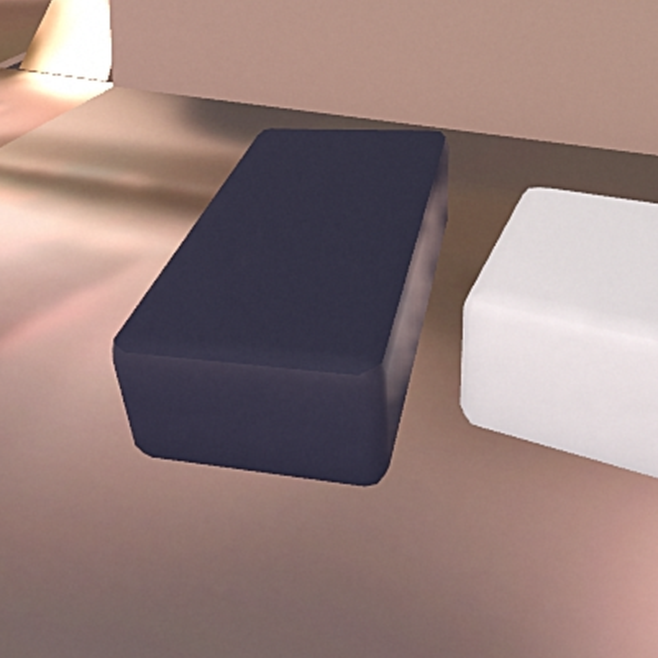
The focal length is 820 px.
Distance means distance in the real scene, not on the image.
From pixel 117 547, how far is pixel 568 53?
176 mm

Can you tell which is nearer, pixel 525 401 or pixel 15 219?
pixel 525 401

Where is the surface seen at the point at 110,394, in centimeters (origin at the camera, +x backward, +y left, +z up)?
(-16.5, 4.4, -1.3)

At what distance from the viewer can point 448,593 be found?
0.13 meters

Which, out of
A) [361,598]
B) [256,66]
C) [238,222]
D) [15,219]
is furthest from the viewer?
[256,66]

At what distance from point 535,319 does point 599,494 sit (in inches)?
1.24

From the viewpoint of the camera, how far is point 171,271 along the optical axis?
0.488ft

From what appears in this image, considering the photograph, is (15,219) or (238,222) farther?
(15,219)

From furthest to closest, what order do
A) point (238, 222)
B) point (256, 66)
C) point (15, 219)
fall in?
point (256, 66) → point (15, 219) → point (238, 222)

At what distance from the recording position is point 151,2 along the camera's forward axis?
0.925 feet

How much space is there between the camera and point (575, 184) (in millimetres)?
222

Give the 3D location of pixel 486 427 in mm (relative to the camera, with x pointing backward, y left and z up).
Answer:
(-149, -27, -17)

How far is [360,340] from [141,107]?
0.19 m

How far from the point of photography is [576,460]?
145mm

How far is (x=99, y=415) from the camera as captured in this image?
160 mm

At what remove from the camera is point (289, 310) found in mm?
137

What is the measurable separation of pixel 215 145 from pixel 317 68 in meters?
0.04

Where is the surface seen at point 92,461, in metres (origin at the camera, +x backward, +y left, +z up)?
(-0.150, 0.044, -0.025)

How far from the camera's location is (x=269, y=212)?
16.4 centimetres

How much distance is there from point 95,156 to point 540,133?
0.14 m

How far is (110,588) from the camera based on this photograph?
0.421 ft
